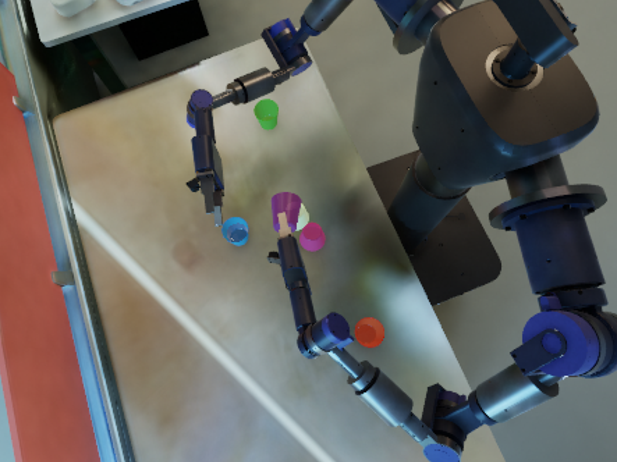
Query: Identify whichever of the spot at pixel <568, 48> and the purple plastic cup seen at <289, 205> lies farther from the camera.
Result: the purple plastic cup seen at <289, 205>
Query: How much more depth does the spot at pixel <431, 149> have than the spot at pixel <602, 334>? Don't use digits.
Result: two hundred seventy-two millimetres
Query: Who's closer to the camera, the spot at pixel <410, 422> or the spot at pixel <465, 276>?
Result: the spot at pixel <410, 422>
